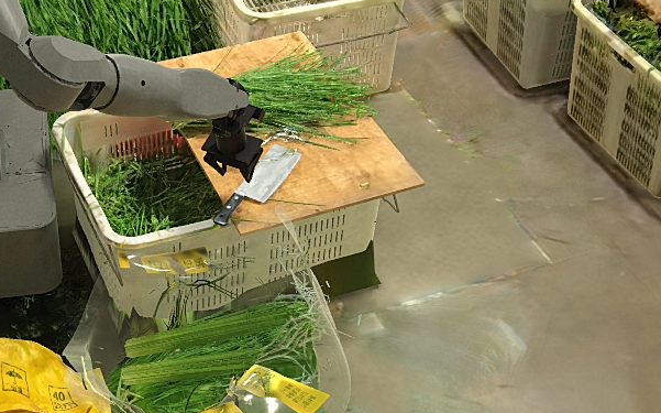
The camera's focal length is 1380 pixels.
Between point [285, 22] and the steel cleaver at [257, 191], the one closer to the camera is the steel cleaver at [257, 191].
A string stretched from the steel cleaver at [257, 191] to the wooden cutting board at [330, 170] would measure 0.17 m.
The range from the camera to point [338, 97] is 3.07 m.
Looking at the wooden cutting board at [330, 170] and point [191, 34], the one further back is point [191, 34].
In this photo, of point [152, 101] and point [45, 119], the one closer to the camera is point [152, 101].
